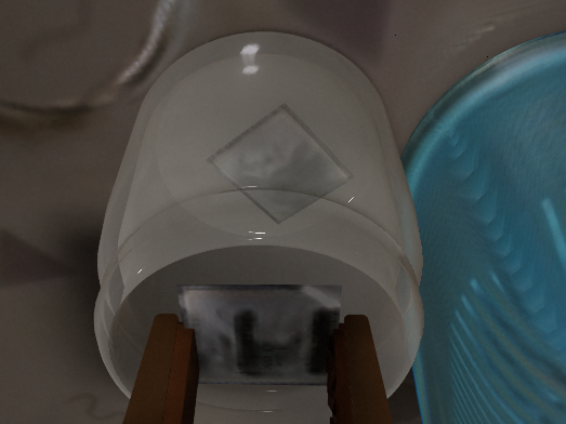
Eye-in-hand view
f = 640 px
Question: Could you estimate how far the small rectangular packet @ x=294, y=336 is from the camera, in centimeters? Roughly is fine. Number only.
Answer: 11

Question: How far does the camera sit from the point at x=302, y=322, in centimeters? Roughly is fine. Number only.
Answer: 11

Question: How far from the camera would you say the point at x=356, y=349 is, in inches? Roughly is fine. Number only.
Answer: 4

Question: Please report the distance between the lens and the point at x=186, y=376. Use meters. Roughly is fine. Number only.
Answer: 0.11

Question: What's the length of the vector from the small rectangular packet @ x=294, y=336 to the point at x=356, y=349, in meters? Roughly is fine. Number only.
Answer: 0.01

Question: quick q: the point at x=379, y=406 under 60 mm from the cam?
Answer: No.

